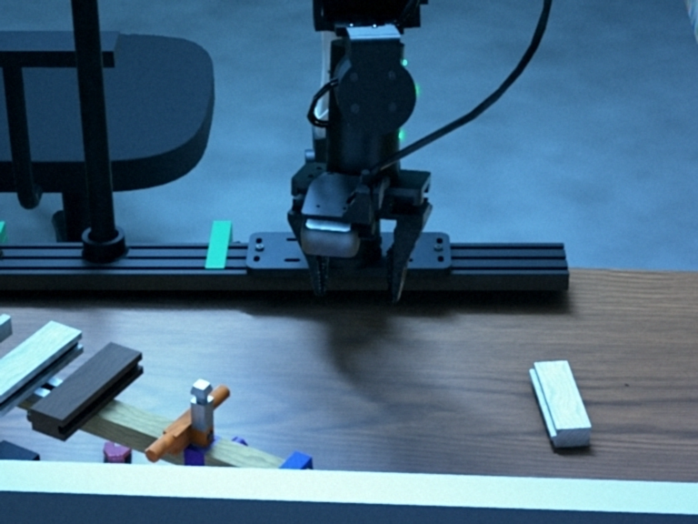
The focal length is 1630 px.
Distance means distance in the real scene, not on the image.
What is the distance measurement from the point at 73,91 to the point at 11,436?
4.233ft

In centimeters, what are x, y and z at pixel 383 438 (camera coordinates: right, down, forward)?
(3.0, 15.4, 142.1)

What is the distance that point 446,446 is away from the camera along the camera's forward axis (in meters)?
1.412

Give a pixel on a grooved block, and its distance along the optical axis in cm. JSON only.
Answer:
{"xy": [51, 355], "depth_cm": 125.1}

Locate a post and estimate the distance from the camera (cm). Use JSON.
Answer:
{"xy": [206, 406], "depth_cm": 116.6}

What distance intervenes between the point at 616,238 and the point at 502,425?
179.7 centimetres

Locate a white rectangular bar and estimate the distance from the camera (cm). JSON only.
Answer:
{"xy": [549, 390], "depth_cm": 144.8}

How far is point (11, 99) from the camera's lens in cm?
230.0

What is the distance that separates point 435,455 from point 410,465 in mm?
26

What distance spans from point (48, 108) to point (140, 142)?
0.643 ft

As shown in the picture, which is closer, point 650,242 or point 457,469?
point 457,469

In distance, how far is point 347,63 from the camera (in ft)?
3.855

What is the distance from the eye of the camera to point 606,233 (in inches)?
126.04

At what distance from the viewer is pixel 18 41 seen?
7.442ft

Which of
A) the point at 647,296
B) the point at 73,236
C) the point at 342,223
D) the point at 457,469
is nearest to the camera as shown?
the point at 342,223

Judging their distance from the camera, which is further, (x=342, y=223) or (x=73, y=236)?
(x=73, y=236)

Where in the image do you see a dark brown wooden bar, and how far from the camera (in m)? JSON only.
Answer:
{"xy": [67, 411], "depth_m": 1.189}

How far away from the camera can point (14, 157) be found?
7.693 ft

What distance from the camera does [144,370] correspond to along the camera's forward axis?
4.950 ft

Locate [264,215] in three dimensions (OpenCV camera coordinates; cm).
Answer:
(-17.0, -9.4, 326.1)

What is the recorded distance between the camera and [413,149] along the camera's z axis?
3.838 feet
